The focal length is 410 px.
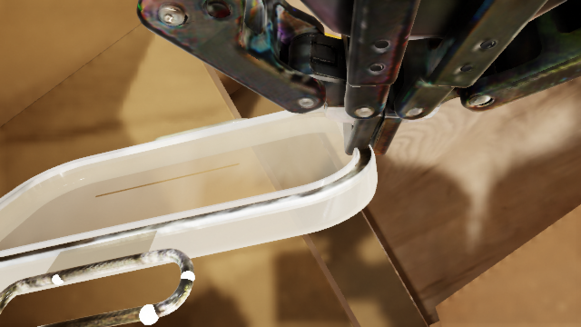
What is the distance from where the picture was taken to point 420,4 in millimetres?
85

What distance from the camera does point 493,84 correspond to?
112mm

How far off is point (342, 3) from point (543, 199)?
67.3cm

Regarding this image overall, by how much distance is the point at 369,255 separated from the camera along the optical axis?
0.57 metres

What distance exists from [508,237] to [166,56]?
23.75 inches

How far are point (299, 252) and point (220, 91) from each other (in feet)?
0.39

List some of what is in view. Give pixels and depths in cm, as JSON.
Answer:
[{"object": "lunch box lid", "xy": [71, 241], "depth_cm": 14.3}]

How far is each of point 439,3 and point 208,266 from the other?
239 millimetres

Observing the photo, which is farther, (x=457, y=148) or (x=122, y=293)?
(x=457, y=148)

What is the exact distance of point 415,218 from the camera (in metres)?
0.67

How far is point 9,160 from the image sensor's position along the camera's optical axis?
303 mm

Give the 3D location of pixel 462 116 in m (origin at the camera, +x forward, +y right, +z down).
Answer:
(0.641, 0.272, -0.074)

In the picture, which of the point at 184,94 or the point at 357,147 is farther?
the point at 184,94

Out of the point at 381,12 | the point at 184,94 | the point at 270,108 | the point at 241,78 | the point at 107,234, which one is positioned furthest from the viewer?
the point at 270,108

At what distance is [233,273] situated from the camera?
0.911 ft

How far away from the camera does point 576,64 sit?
0.10 m

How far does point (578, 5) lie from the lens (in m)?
0.11

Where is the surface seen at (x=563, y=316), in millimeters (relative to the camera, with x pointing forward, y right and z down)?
(386, 260, 146)
